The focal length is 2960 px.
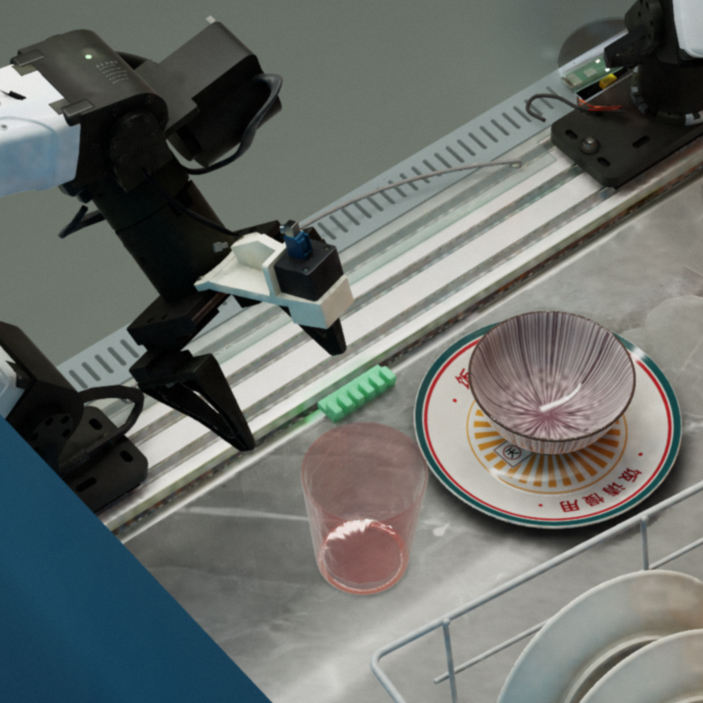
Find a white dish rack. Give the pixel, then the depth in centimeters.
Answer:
[556,560], 180.1 centimeters

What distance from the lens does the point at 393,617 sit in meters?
1.914

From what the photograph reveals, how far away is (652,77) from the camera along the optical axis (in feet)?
7.074

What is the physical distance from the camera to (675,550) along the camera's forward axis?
195.0 centimetres

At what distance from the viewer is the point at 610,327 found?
207.0 centimetres

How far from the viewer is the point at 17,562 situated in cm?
86.3

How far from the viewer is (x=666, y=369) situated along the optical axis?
2047mm

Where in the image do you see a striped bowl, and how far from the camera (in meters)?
[571, 401], 2.001 meters

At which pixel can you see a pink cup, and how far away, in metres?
[375, 498], 1.942 metres

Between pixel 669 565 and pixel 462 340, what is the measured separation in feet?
0.724

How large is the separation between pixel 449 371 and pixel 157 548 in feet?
0.787

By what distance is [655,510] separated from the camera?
1.826 m

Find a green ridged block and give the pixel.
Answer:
(383, 377)

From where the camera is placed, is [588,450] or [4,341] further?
[588,450]

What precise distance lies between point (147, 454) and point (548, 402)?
10.78 inches

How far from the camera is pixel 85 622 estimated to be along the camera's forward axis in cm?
84.0

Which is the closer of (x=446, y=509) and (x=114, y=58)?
(x=114, y=58)

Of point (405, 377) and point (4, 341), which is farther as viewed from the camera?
point (405, 377)

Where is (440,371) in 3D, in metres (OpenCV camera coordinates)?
(0.061, 0.013, 2.024)

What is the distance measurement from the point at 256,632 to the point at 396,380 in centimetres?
22.2

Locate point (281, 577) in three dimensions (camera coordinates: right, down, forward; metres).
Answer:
(-0.046, 0.148, 1.933)
